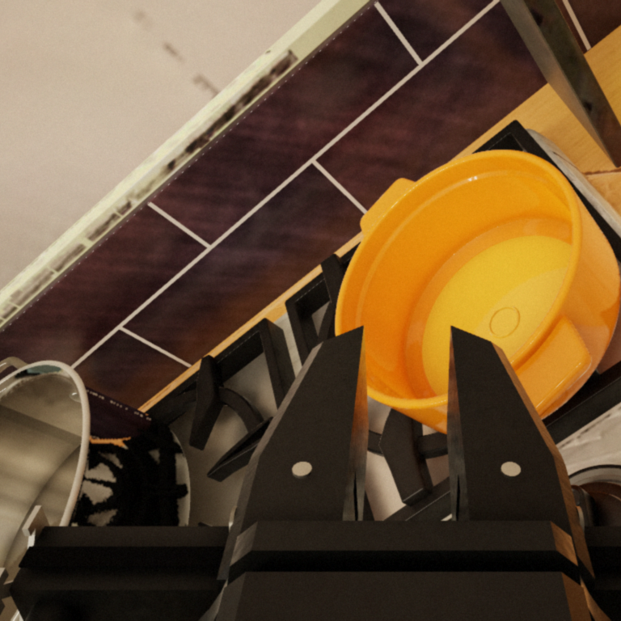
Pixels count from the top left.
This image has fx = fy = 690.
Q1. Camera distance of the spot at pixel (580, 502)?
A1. 19.4 cm

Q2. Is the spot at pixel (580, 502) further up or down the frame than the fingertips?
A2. down

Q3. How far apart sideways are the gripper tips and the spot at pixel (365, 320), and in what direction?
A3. left by 1.5 cm

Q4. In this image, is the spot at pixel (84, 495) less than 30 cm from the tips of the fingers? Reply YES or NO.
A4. YES

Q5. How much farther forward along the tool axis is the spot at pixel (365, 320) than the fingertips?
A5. 10.1 cm

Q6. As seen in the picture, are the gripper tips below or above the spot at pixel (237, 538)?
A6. above

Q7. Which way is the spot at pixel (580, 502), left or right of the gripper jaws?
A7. right

